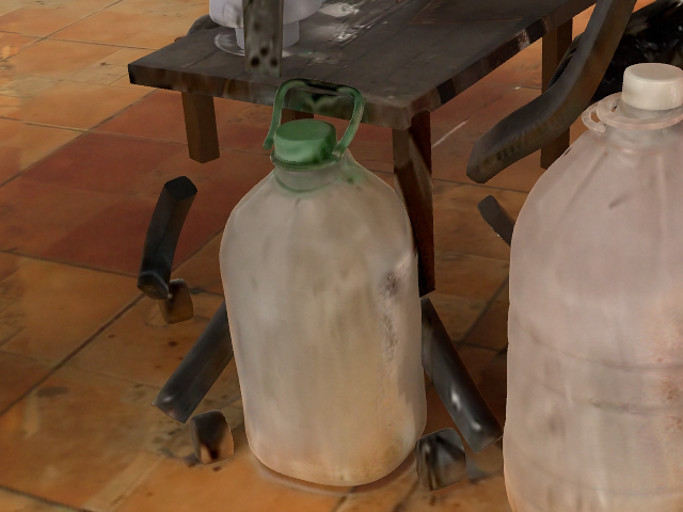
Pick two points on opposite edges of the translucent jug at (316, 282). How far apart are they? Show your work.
True size ≈ 16.8 cm
Endpoints: (223, 288), (418, 276)
Size in the image = √((418 − 223)² + (288 − 276)²) = 195 px
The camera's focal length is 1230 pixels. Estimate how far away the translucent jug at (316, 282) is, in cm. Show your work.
Depth = focal length × true size / size in the image = 1230 × 16.8 / 195 = 106.0 cm
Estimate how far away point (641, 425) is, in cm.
91.0
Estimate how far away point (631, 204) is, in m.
0.853
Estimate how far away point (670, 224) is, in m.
0.846
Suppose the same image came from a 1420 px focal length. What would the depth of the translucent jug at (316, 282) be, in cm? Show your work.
Depth = focal length × true size / size in the image = 1420 × 16.8 / 195 = 122.3 cm
